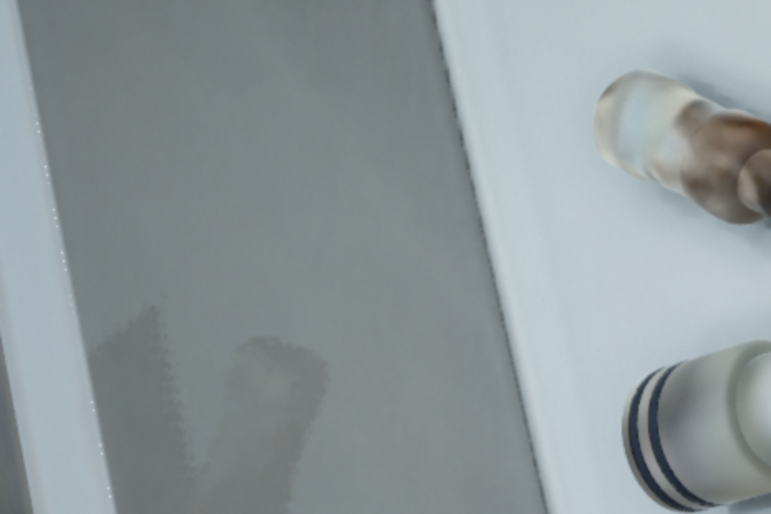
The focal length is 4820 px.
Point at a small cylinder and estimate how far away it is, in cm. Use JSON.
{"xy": [730, 181], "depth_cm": 83.7}
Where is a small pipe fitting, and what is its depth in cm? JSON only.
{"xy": [700, 443], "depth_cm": 82.4}
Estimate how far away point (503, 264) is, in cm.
90.4
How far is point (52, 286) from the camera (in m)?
0.837
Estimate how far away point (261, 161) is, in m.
0.877
